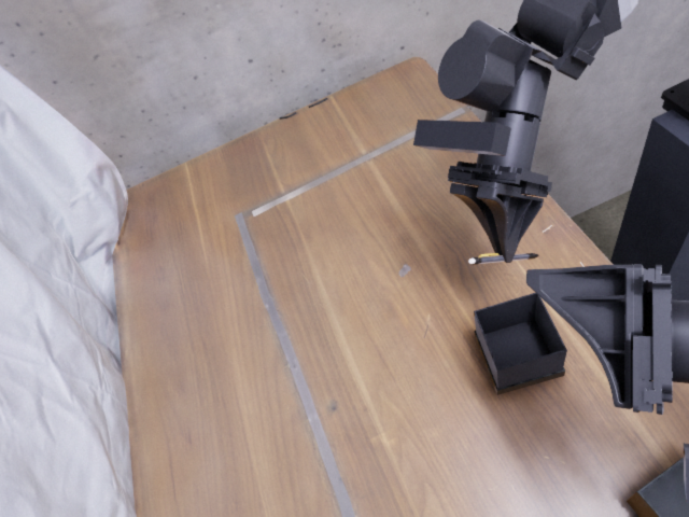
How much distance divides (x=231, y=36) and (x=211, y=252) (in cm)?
40.4

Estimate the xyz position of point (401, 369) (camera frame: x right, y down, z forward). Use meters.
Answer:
(0.079, 0.154, 0.684)

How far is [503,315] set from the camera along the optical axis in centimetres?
64.0

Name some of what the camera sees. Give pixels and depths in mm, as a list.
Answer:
- black box (533, 350): 643 mm

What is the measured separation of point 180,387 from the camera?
2.511 feet

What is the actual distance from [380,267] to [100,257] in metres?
0.54

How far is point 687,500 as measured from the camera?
0.28 m

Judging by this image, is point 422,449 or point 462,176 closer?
point 462,176

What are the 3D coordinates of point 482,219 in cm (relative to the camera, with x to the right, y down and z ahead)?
(15.2, -4.3, 54.0)

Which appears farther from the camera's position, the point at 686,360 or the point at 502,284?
the point at 502,284

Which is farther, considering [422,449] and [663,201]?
[663,201]

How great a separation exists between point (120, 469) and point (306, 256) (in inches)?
15.95

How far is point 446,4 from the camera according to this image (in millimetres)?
1018

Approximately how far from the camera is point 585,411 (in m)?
0.59

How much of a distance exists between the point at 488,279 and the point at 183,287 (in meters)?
0.52

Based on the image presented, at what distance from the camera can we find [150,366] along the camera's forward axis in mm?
802

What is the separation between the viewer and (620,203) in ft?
5.70

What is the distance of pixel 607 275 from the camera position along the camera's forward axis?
0.37m
